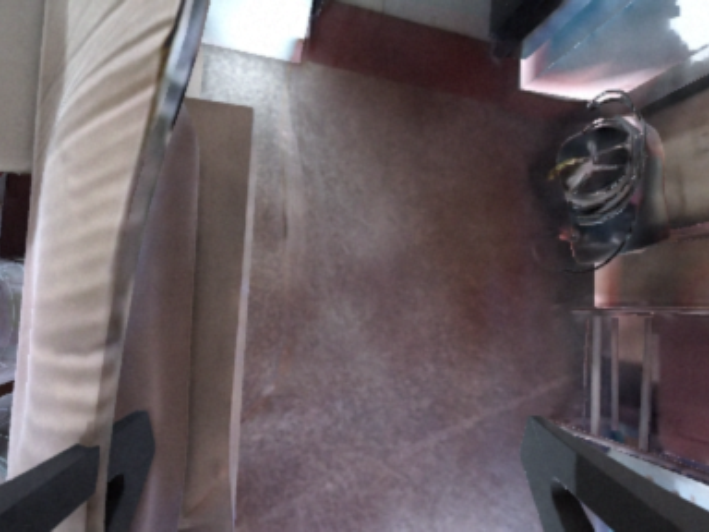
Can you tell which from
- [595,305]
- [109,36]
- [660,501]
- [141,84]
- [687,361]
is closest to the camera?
[660,501]

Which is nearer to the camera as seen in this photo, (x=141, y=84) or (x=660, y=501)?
(x=660, y=501)

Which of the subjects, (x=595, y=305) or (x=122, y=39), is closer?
(x=122, y=39)

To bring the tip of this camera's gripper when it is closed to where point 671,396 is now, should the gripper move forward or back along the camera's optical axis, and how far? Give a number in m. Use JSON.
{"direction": "forward", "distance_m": 0.932}

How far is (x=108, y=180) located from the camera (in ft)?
0.294

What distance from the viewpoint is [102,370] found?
0.263ft

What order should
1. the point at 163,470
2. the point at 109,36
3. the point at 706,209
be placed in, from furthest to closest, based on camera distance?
1. the point at 706,209
2. the point at 163,470
3. the point at 109,36

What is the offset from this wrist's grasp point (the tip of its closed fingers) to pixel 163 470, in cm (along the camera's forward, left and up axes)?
(32.1, 21.0, -18.4)

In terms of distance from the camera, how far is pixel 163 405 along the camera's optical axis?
16.66 inches

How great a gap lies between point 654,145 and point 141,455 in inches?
59.34

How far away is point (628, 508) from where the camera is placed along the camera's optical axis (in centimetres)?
7.0

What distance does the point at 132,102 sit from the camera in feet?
0.309

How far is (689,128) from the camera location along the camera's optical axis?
3.854ft

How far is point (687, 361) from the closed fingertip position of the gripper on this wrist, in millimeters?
1251

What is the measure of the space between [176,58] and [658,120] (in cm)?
156.8

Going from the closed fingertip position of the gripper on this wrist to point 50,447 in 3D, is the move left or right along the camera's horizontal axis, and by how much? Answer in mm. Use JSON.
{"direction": "left", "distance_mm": 63}

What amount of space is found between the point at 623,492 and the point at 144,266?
34.1cm

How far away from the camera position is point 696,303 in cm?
109.5

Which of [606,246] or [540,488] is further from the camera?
[606,246]

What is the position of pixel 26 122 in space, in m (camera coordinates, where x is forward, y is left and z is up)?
(0.191, 0.168, 0.073)

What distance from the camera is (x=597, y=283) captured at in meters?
1.381

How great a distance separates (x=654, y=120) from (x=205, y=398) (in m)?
1.495

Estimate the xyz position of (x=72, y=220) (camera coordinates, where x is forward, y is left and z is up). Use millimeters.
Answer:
(93, 70, 11)

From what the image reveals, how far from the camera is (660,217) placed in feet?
4.062

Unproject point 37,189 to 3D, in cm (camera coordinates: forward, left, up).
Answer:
(17.0, 14.4, 3.5)

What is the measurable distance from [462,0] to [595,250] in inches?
37.90

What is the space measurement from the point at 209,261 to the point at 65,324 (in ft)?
1.668
